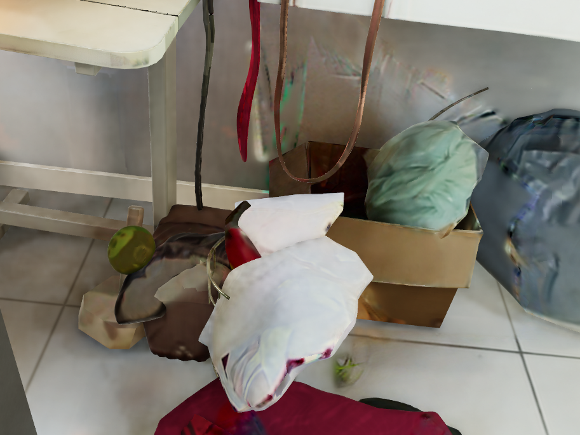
<question>Pick the farther one: the green ball at pixel (140, 249) or the black power cord at pixel (208, 54).</question>
<answer>It's the green ball.</answer>
<question>Say how much deeper pixel (561, 157) sits than the white bag at pixel (287, 291). Report lengths in cm. Round it.</question>
<answer>The gap is 38 centimetres.</answer>
<question>If I'm looking through this camera, how far away is the mint green plastic bag at pixel (398, 192), in cm? Round it.</question>
<answer>Around 109 centimetres.</answer>
<question>How far is pixel (305, 421) from me, looking through this camera, in cm? Round it.</question>
<answer>The camera is 93 centimetres from pixel (305, 421).</answer>
<question>Depth to pixel (224, 402), please. Report lengths in cm. Round it.</question>
<answer>I'd estimate 94 centimetres.</answer>
<question>Is pixel (338, 204) less than 50 centimetres out from the lens? (Y/N)</question>
<answer>N.</answer>
<question>Is pixel (180, 237) further away from the camera than pixel (523, 269)? (Y/N)</question>
<answer>N.</answer>
<question>From this vantage point, how far off is pixel (391, 433), in cm? Round it.</question>
<answer>Around 94 centimetres.</answer>
